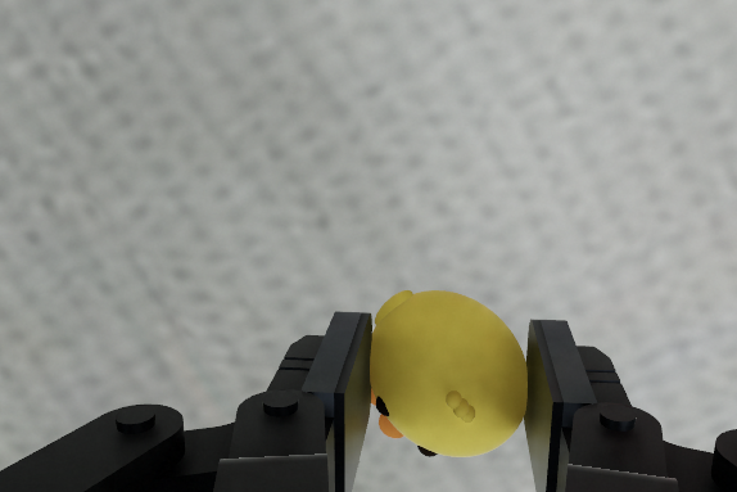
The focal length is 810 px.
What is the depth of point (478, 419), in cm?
14.5
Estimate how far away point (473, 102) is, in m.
0.232
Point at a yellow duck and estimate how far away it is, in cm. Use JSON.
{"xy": [462, 400], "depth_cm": 14.3}
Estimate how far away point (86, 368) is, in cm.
26.1
